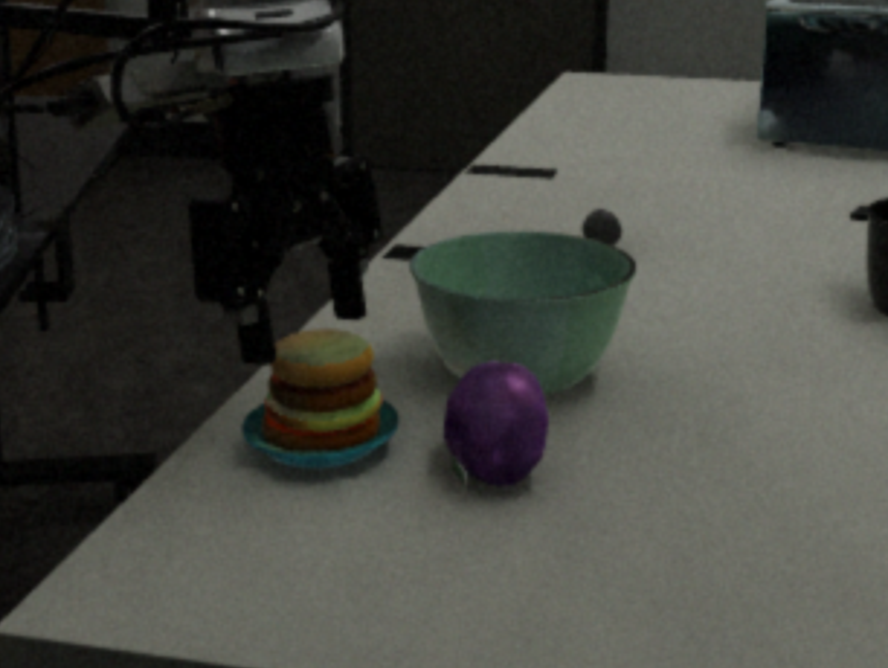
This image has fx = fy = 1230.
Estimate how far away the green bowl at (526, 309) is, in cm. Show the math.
True size: about 14.2 cm
Edges: (418, 285), (617, 326)
Size in the image = sqrt((617 - 418)^2 + (326 - 285)^2) = 203 px
Depth = focal length * true size / size in the image = 1230 * 14.2 / 203 = 86.0 cm
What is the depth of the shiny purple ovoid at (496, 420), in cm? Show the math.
True size: about 7.3 cm
Edges: (496, 360), (496, 485)
Size in the image = 485 - 360 = 125 px
Depth = focal length * true size / size in the image = 1230 * 7.3 / 125 = 71.8 cm
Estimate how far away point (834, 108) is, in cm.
163.6
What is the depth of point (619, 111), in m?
1.93
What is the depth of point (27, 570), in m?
2.06
